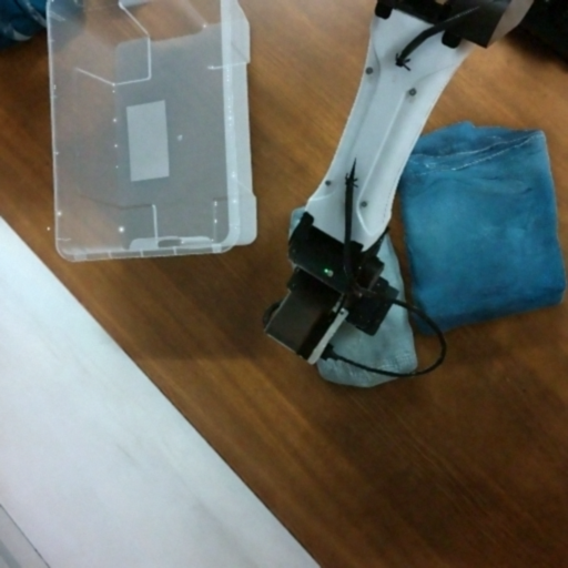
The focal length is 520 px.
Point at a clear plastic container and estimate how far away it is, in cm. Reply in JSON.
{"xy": [140, 142], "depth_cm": 84.4}
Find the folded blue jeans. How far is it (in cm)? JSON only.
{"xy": [507, 263], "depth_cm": 64.3}
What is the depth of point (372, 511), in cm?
75.3
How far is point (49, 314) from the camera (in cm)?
80.2
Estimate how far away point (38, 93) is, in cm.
91.1
